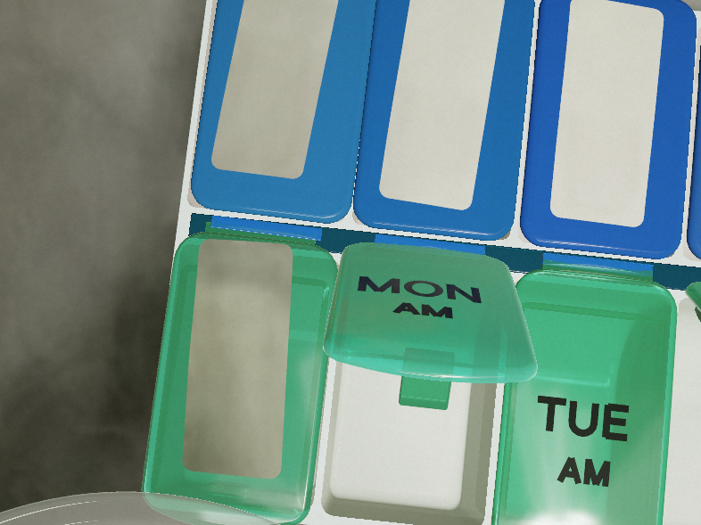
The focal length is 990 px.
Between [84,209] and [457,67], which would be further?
[84,209]

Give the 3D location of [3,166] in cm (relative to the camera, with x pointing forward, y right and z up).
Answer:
(18.5, -6.4, 1.8)

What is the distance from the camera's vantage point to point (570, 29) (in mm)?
158

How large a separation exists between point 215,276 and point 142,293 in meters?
0.037

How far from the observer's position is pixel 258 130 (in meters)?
0.155

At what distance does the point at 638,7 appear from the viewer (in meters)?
0.159

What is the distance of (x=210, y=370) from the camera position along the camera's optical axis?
0.149 m

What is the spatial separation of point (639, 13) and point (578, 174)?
0.092 feet

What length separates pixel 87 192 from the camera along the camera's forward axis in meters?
0.185

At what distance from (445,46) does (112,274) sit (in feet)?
0.244

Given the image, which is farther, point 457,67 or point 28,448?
point 28,448

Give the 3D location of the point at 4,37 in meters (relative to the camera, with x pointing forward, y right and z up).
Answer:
(0.190, -0.066, 0.042)

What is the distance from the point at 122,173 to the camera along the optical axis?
18.6cm

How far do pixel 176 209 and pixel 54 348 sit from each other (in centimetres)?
3.4

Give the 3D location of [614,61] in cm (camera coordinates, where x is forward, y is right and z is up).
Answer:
(15.7, 4.1, 3.2)

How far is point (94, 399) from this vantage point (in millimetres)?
180

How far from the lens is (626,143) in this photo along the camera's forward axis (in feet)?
0.507

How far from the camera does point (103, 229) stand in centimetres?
18.5

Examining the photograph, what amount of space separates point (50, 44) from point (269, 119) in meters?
0.059
